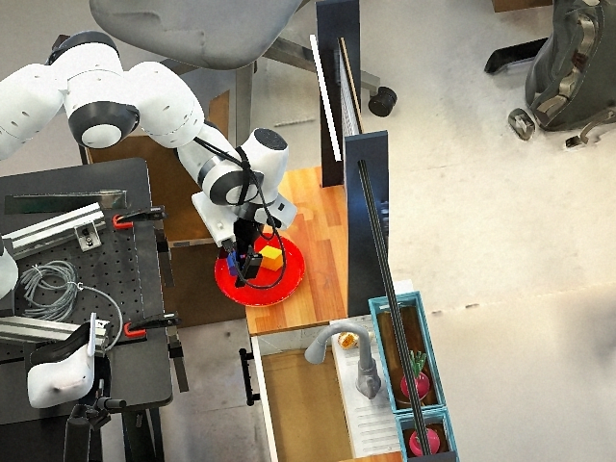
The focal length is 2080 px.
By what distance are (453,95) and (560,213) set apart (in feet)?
1.500

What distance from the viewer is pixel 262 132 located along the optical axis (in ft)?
12.852

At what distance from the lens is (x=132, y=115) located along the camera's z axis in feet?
11.739

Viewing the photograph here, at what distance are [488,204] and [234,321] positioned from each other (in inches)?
27.24

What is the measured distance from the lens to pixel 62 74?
3.589 meters

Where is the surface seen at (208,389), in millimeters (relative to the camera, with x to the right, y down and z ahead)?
(-227, 361, 4745)

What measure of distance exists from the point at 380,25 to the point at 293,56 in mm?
356

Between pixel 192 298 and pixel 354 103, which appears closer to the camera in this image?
pixel 354 103

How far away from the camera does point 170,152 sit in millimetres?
4721

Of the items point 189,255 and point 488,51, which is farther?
point 488,51

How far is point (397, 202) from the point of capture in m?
5.052

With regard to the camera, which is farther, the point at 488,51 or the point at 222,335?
the point at 488,51

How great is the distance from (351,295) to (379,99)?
3.899 feet

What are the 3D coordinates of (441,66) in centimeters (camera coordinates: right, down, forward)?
(34.1, -42.0, 531.8)

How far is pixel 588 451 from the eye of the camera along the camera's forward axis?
4.591 meters

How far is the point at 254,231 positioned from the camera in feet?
13.193

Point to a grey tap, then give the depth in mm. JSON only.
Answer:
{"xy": [365, 355], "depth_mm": 3943}

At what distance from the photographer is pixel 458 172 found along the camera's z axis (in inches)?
200.79
